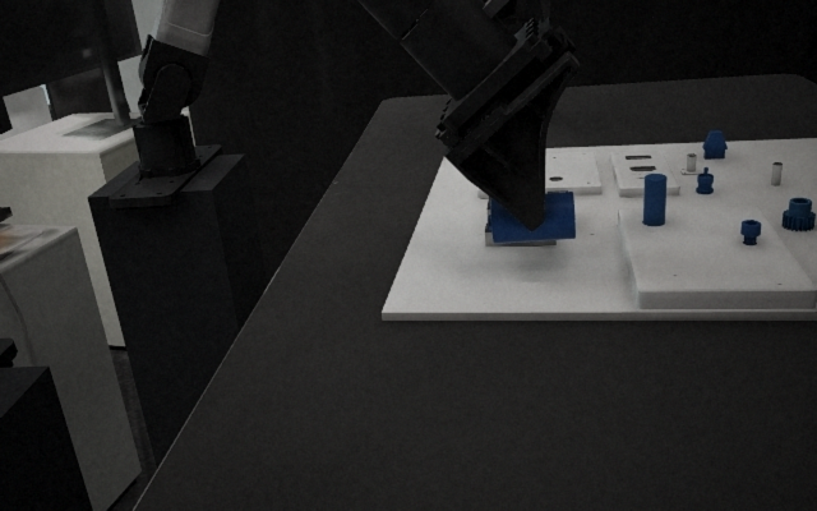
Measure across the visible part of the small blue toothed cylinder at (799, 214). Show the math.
Real span ~ 2.6 cm
Endpoints: (799, 198), (799, 231)
Span in the image = 231 - 198 = 33 px
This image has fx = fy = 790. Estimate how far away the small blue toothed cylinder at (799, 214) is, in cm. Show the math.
Depth = focal length * real span / span in the image = 790 * 2.6 / 33 = 62.2 cm
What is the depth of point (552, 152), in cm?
83.7
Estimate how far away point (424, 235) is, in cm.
64.9
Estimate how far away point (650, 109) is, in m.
0.999
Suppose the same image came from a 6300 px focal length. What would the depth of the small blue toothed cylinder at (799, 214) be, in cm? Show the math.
Depth = focal length * real span / span in the image = 6300 * 2.6 / 33 = 496.4 cm
